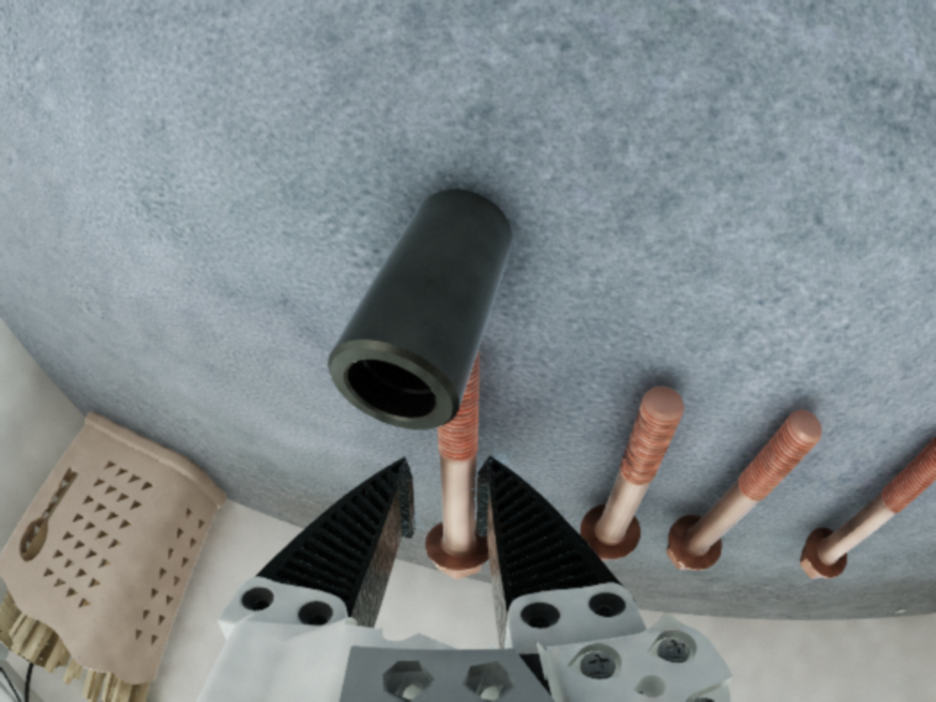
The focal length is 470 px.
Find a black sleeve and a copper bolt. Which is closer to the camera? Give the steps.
Black sleeve: at (419, 335), depth ≈ 5.4 cm
Copper bolt: at (799, 436), depth ≈ 8.6 cm
Depths: 5.4 < 8.6
Closer to the camera: black sleeve
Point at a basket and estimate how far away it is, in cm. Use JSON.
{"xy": [160, 512], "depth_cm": 22.7}
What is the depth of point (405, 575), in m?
0.27
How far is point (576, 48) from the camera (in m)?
0.05
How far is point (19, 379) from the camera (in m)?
0.23
